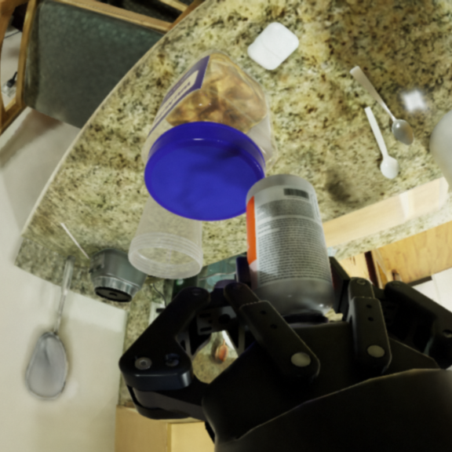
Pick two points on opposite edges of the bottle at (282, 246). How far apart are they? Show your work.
Actual size ≈ 4.6 cm
Endpoints: (247, 252), (325, 241)
Apparent size = √((325 − 247)² + (252 − 241)²) = 79 px
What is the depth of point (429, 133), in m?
0.366
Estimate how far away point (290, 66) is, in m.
0.300
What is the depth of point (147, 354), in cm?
7.7
